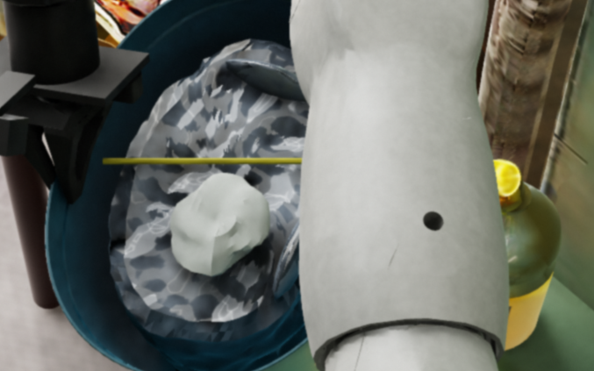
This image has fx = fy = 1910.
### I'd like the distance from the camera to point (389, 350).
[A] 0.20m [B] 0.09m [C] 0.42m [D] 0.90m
D

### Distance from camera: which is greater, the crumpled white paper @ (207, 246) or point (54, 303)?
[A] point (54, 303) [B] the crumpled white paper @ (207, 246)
A

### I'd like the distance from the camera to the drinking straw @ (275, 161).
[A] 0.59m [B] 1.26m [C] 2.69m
B

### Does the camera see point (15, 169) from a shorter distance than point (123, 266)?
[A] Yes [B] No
B

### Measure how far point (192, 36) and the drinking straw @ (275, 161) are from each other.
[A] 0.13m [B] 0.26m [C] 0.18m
A

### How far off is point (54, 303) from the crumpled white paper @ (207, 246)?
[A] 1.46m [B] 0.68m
A

